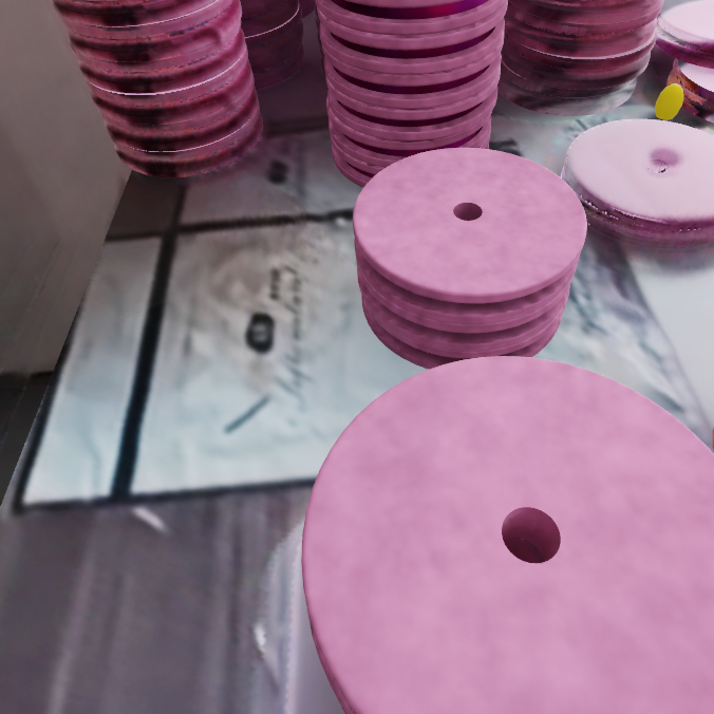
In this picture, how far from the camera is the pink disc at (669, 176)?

0.279 meters

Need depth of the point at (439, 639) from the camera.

0.101 meters

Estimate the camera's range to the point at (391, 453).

0.124 meters

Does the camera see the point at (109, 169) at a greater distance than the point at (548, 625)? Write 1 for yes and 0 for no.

1

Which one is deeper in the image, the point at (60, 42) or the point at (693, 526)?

the point at (60, 42)

